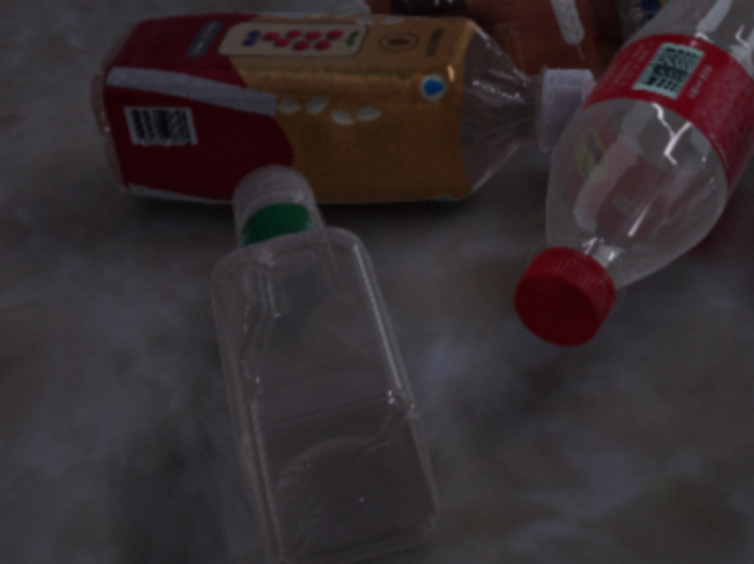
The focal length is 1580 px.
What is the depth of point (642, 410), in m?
0.502
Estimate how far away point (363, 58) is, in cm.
59.6
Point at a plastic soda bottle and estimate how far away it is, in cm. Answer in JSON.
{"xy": [644, 117], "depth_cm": 53.1}
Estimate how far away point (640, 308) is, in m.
0.544
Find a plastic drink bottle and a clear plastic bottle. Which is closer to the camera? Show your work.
Plastic drink bottle: pixel (331, 78), depth ≈ 59.0 cm
Clear plastic bottle: pixel (304, 312), depth ≈ 48.1 cm
Compare the depths: 48.1 < 59.0
Closer: clear plastic bottle
